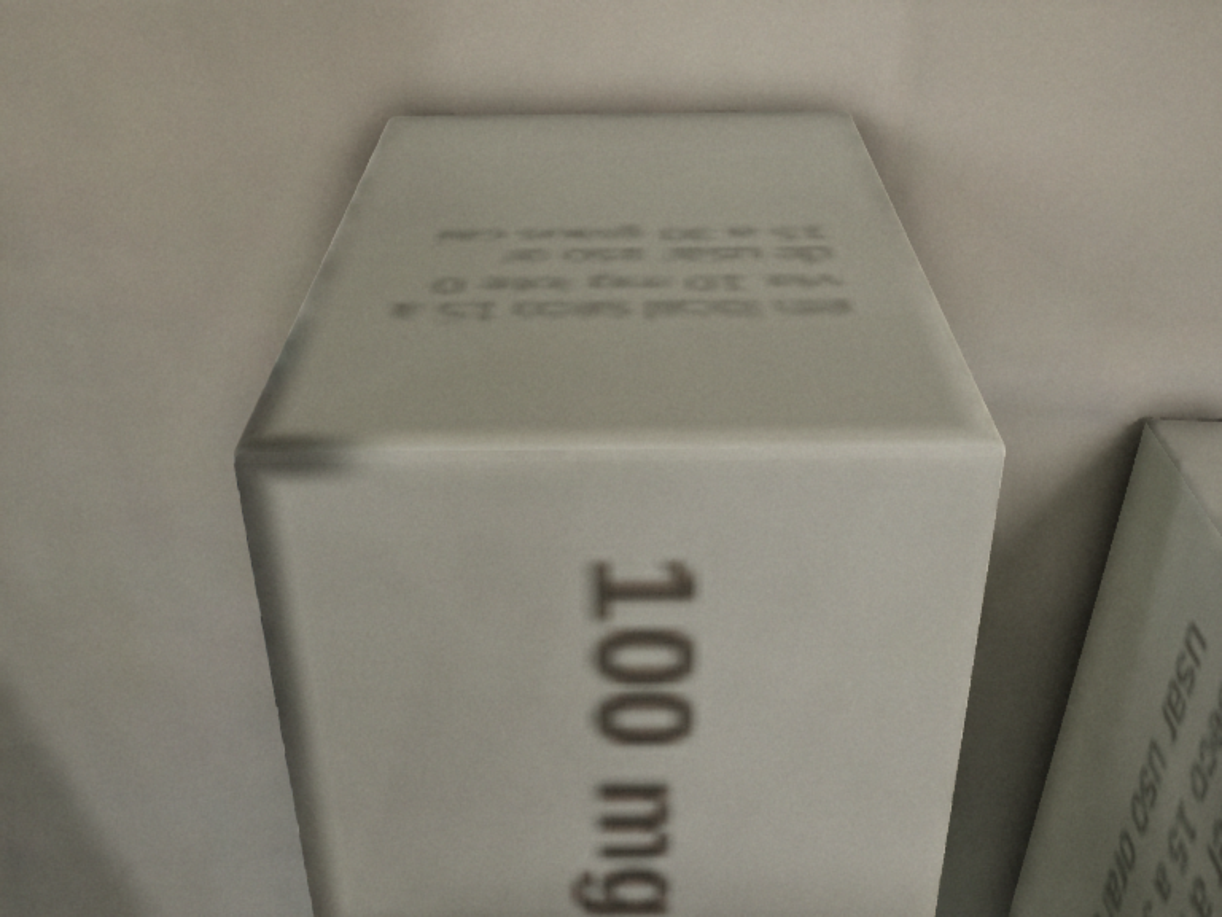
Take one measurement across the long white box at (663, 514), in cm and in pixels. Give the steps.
Physical span ≈ 3.3 cm
Edges: (241, 514), (995, 514)
Span in the image = 995 - 241 = 754 px
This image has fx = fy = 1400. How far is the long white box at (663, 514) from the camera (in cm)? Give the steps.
Distance = focal length * physical span / span in the image = 1400 * 3.3 / 754 = 6.1 cm
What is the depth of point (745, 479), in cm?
6.0
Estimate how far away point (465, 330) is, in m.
0.069
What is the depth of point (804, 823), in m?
0.070
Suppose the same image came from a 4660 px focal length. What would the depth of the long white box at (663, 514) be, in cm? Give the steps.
Distance = focal length * physical span / span in the image = 4660 * 3.3 / 754 = 20.4 cm
